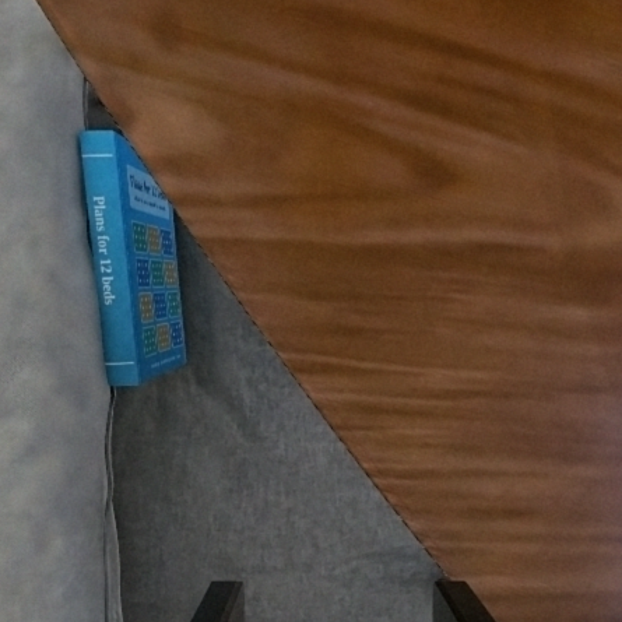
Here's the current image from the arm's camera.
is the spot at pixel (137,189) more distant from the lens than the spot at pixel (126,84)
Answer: Yes.
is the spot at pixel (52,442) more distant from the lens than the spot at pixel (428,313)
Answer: Yes.
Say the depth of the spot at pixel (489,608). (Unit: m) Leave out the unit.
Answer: 0.181
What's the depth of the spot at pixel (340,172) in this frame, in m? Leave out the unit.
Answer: 0.203
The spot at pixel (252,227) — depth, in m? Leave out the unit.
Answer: 0.195
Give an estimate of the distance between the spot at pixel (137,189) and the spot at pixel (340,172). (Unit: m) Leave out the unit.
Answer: 0.429
